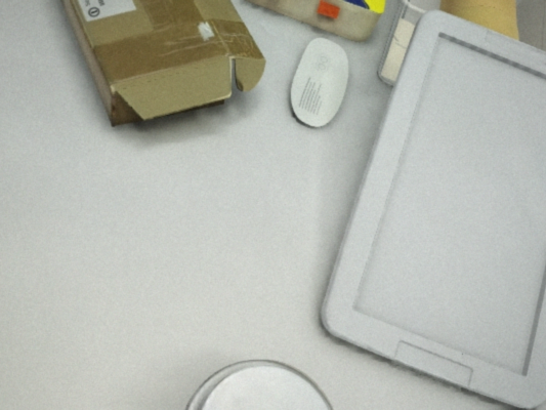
How much distance separates the camera from the white bin lid near 448,208? Answer in a sentence. The estimated depth of the white bin lid near 448,208 from the camera is 508 mm.
Along the viewing direction, how far away is the surface at 53,39? Answer in a sentence. Looking through the camera, the surface at 53,39 is about 579 mm away.
Now find how far the white bin lid near 448,208 is from the surface at 251,230. Answer in a sentence. In the real scene, the surface at 251,230 and the white bin lid near 448,208 are separated by 179 mm, point to point.
Guess how far the surface at 263,179 is from the lens. Answer in a sentence. Looking through the camera, the surface at 263,179 is about 546 mm away.
